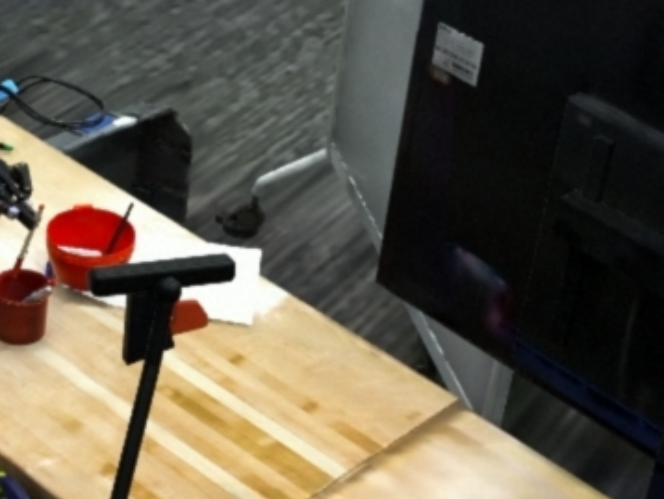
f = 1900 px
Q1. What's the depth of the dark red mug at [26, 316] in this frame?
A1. 2.72 m.

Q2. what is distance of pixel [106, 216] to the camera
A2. Close to 2.94 m.

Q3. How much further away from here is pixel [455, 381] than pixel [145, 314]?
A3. 1.85 m behind.

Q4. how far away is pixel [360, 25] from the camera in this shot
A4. It's 4.52 m away.

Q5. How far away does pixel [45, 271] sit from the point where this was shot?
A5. Estimated at 2.90 m.

